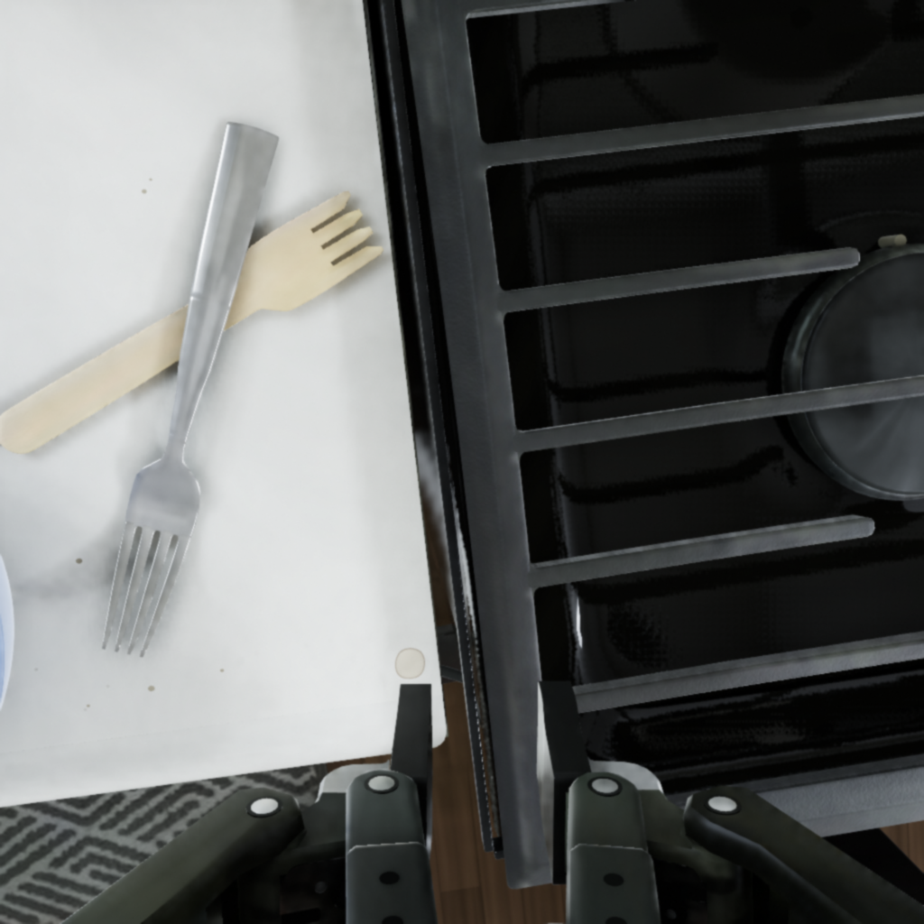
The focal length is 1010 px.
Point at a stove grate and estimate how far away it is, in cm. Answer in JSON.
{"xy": [426, 32], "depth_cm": 34.3}
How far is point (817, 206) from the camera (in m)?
0.427
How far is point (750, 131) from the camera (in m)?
0.355
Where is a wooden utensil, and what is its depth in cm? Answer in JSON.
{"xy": [299, 278], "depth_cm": 37.9}
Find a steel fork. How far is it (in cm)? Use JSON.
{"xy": [248, 161], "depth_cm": 37.0}
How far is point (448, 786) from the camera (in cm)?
138.6
